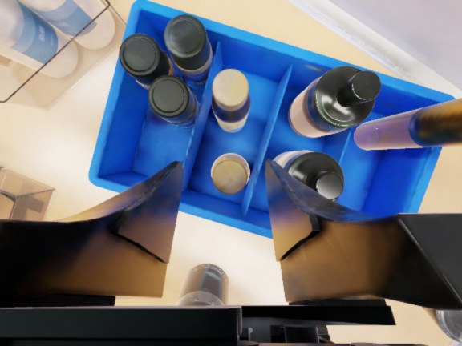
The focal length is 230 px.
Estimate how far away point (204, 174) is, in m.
0.32
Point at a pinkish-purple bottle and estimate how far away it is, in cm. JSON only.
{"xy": [399, 126], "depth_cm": 22.4}
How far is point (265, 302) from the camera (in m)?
0.34
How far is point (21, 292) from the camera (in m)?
0.04
